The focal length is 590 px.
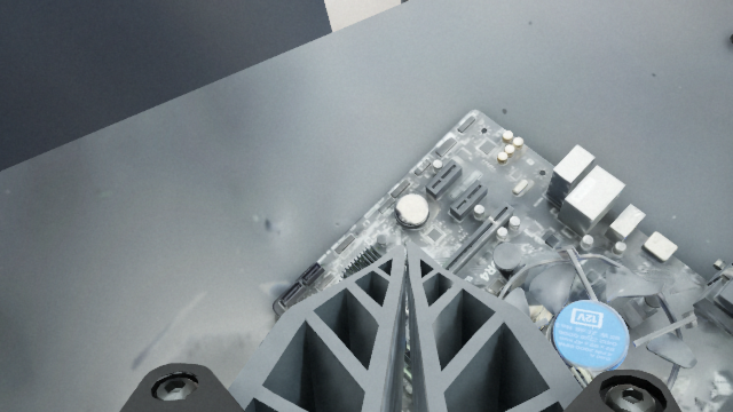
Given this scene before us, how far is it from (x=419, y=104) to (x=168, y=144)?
183mm

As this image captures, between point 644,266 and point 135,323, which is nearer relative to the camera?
point 644,266

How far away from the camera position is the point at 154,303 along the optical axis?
378 mm

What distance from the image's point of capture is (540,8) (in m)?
0.434

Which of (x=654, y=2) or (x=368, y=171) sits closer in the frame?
(x=368, y=171)

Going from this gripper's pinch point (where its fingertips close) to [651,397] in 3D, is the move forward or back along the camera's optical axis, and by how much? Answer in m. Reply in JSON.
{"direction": "back", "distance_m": 0.068}

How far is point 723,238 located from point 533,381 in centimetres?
33.6

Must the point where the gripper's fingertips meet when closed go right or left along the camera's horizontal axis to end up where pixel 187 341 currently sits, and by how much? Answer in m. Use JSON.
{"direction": "left", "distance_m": 0.119}

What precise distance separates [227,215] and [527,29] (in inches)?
9.91

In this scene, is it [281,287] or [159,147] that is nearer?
[281,287]

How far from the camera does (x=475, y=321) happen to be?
90 mm

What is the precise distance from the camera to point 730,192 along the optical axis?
35.9cm

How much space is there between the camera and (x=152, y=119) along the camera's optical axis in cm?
43.8

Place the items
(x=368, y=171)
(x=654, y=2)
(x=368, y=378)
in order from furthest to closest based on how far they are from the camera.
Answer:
1. (x=654, y=2)
2. (x=368, y=171)
3. (x=368, y=378)

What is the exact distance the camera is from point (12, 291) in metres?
0.395

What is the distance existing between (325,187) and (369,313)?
31.5 cm

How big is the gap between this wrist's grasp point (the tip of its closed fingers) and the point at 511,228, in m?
0.242

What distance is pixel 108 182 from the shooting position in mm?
420

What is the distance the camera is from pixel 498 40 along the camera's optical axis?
1.402ft

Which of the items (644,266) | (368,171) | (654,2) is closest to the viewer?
(644,266)

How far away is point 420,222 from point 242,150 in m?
0.142

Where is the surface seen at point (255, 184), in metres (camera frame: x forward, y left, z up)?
(0.404, 0.076, 0.014)

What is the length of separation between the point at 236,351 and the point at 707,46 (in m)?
0.372

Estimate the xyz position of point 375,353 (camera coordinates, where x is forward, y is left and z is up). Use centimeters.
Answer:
(7.4, -0.1, -1.9)

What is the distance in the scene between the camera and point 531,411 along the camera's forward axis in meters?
0.064

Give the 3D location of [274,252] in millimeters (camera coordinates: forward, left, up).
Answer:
(382, 60, -30)

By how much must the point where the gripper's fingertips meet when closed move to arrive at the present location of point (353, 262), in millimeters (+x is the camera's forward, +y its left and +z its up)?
(239, 17, -19)
